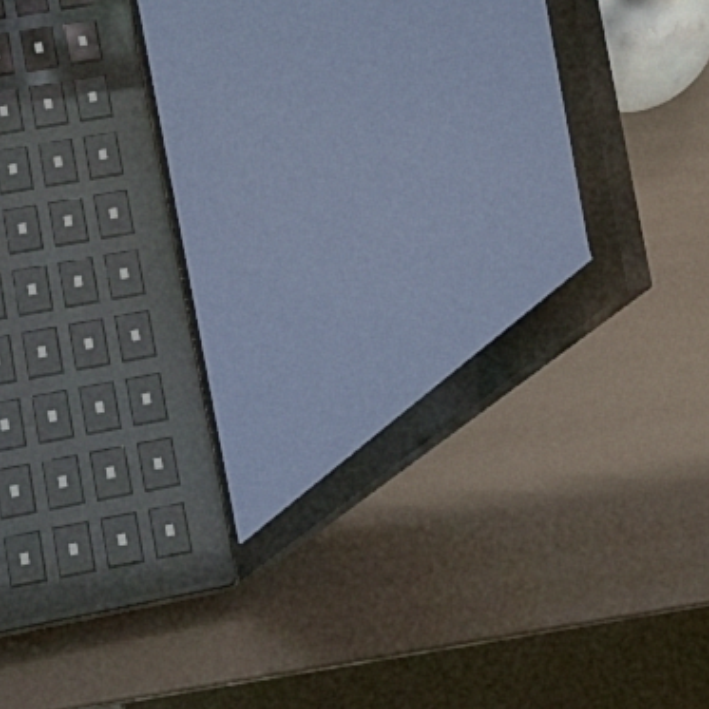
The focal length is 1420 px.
Q: Is point (40, 282) less than 40 in away from where the picture was taken? Answer yes or no.
A: yes
Q: I'd like the distance from the camera to point (548, 605). I need it in inches.
A: 18.6 in
Q: Compared with point (559, 527), is point (400, 8) farther from the camera? Answer yes or no.
A: no
Q: How much farther into the scene does point (286, 694) lie than point (42, 261) in inches?
A: 26.9 in
Q: Would point (291, 65) be more than 30 in from the camera in this shot? Answer yes or no.
A: no
